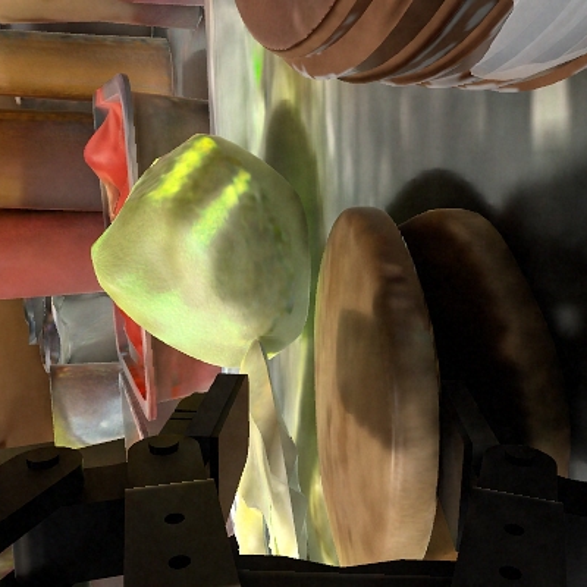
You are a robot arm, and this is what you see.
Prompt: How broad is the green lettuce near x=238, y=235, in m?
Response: 0.08 m

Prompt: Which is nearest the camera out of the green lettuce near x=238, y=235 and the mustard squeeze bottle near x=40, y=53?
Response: the green lettuce

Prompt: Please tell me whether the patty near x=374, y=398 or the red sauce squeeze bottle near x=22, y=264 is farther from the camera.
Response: the red sauce squeeze bottle

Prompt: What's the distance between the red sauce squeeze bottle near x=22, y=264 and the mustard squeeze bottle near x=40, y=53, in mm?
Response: 167 mm

